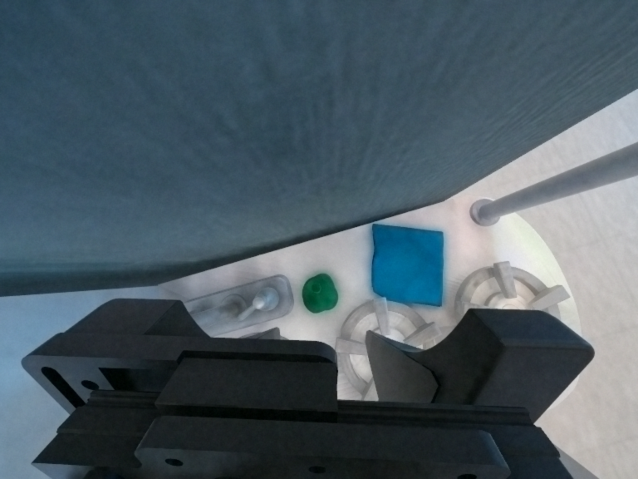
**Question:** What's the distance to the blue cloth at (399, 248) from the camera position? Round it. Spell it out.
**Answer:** thirty centimetres

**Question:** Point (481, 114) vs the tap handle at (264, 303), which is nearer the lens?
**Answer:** point (481, 114)

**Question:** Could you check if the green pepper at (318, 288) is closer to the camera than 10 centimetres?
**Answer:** no

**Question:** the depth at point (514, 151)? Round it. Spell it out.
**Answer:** nineteen centimetres

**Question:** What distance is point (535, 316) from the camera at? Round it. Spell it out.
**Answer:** five centimetres

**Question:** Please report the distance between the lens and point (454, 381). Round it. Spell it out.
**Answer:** six centimetres

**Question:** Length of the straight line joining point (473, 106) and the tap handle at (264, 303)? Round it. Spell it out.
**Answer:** twenty-four centimetres

